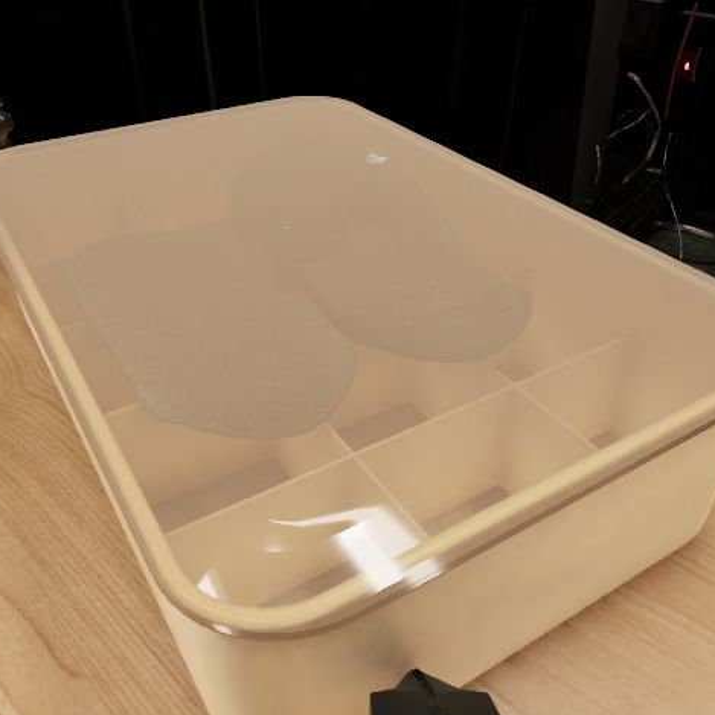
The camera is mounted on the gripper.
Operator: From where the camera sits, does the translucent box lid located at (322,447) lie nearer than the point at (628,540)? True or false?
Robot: true
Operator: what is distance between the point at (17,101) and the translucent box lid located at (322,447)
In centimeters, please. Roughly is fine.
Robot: 131
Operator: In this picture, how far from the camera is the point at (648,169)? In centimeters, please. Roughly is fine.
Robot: 166
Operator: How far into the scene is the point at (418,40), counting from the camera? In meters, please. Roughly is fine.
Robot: 1.60
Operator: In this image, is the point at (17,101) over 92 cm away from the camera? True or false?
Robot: true
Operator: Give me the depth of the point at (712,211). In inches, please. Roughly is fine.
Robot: 74
